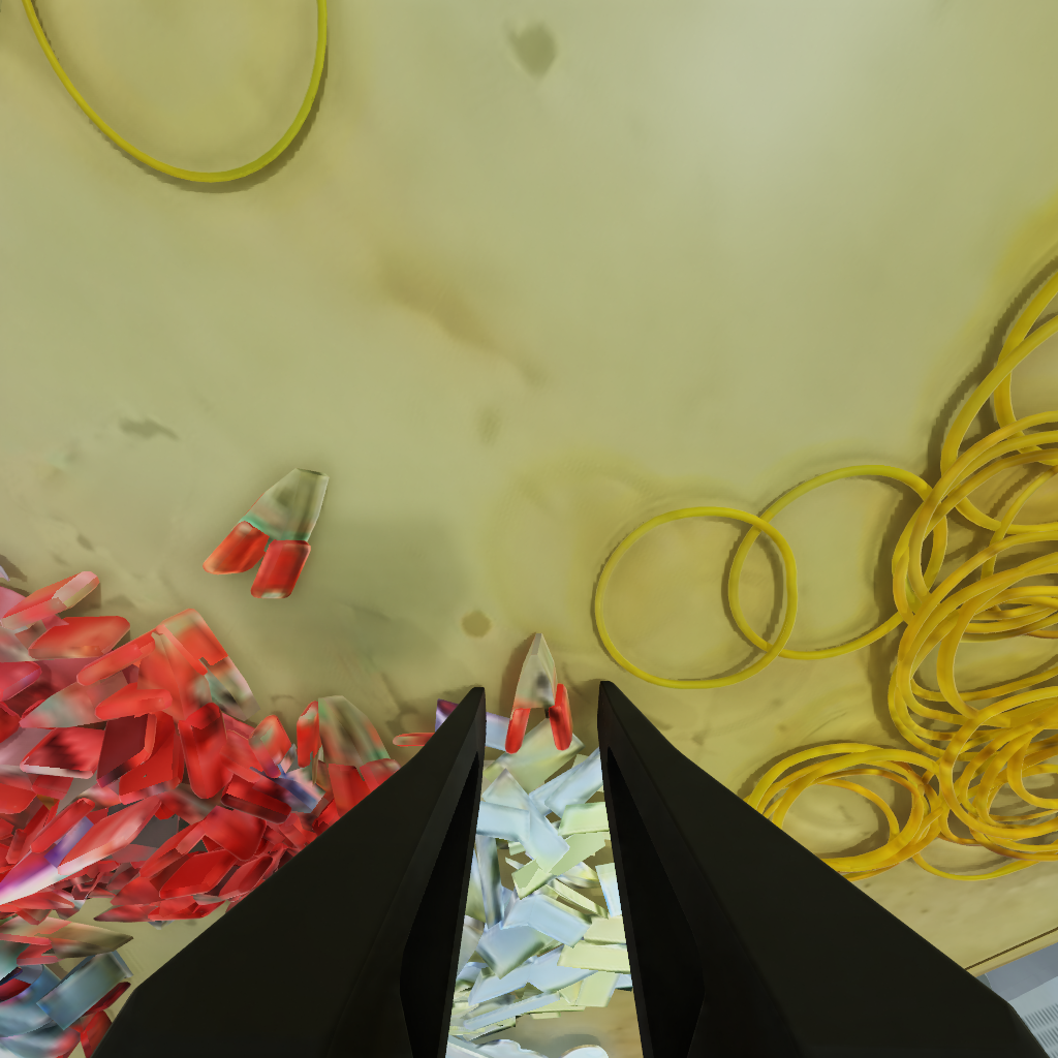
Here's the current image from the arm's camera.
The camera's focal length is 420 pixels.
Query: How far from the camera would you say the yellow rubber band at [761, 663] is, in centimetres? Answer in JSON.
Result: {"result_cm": 9.9}
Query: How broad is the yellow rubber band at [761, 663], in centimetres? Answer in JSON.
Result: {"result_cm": 4.5}
